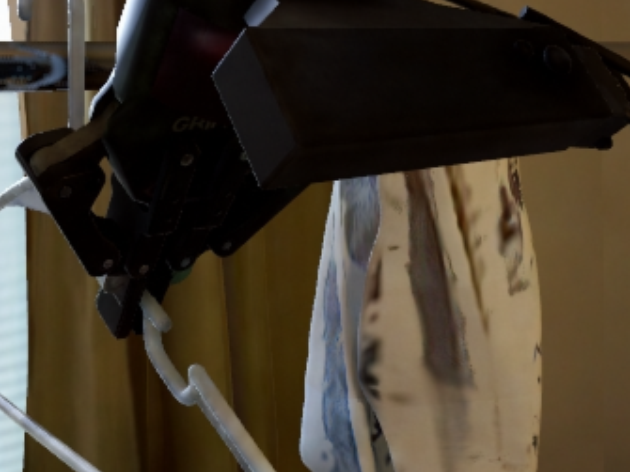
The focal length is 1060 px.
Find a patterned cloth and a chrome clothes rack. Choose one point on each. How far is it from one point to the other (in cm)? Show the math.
Patterned cloth: at (392, 440), depth: about 57.5 cm
Chrome clothes rack: at (44, 64), depth: about 46.1 cm
Gap across the image: about 25.9 cm
Depth gap = 57.5 - 46.1 = 11.4 cm
Straight-line distance = sqrt(gap across the image^2 + depth gap^2) = sqrt(25.9^2 + 11.4^2) = 28.3 cm
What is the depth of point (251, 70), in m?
0.267
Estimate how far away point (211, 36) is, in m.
0.326
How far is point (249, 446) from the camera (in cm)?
37.6
